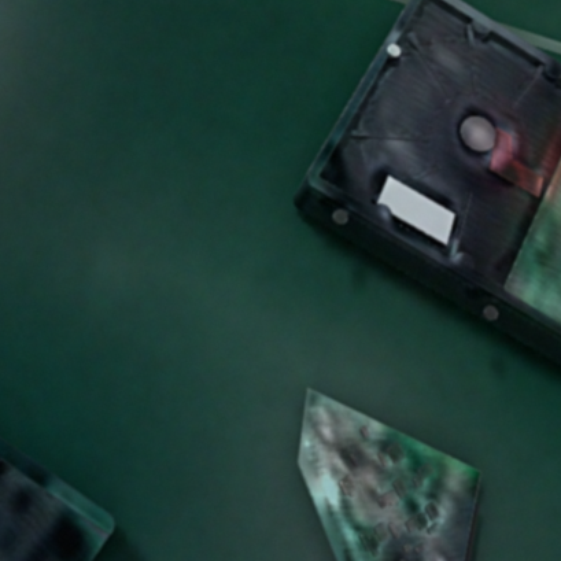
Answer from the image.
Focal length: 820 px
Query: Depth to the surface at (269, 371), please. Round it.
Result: 11 in
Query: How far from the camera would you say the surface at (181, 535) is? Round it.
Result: 10 in
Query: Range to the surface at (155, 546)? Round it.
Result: 10 in
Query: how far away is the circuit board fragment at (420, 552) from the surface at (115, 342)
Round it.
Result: 5 in
